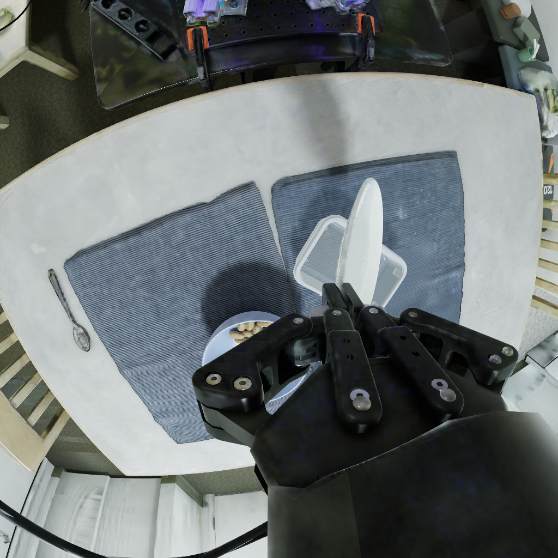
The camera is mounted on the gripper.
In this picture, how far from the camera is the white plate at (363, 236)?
About 9 inches

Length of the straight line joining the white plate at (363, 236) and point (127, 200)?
About 12 inches

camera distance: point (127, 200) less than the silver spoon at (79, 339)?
Yes

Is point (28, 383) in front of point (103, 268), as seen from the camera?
No

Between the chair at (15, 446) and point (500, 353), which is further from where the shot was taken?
The chair at (15, 446)

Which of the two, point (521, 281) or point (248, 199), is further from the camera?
Point (521, 281)

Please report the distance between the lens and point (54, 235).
About 13 inches

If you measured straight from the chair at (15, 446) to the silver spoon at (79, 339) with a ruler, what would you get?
About 15 inches

